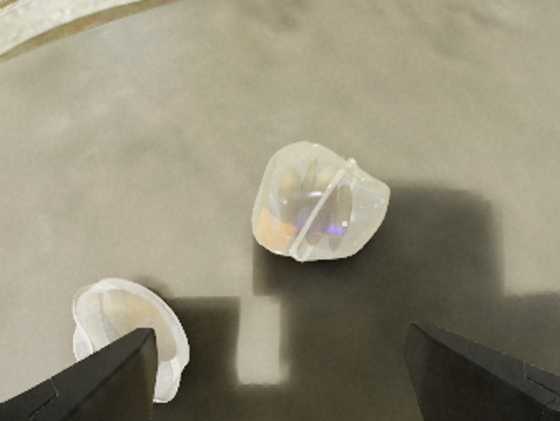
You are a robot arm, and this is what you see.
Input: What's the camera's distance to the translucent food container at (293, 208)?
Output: 14.9cm
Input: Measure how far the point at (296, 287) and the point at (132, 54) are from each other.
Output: 15.3cm
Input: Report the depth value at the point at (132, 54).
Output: 23.1cm
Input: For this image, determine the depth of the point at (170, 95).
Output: 21.7cm
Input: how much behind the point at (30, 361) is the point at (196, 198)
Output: 3.5cm
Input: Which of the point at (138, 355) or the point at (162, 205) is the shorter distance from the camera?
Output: The point at (138, 355)
